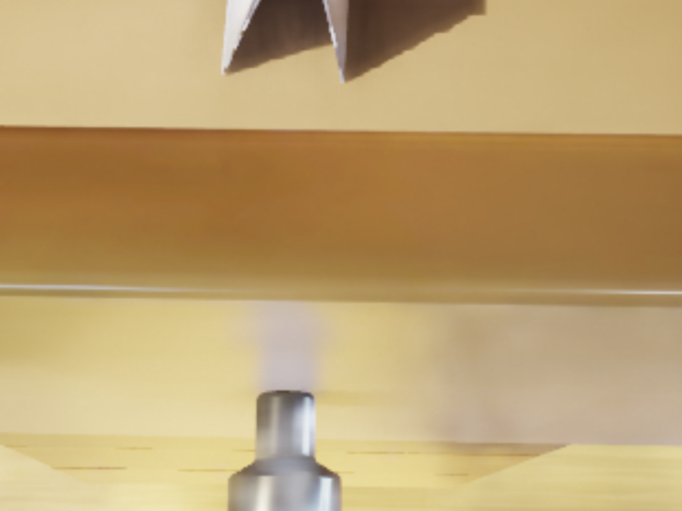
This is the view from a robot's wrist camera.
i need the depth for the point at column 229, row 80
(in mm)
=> About 216 millimeters
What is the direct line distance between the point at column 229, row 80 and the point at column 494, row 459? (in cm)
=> About 59.8 centimeters
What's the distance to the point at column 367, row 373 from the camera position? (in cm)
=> About 13.3 centimeters
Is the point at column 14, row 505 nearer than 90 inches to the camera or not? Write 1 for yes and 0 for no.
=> 1
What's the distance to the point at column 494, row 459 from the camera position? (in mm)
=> About 775 millimeters
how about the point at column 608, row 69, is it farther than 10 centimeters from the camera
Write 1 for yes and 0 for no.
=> 1
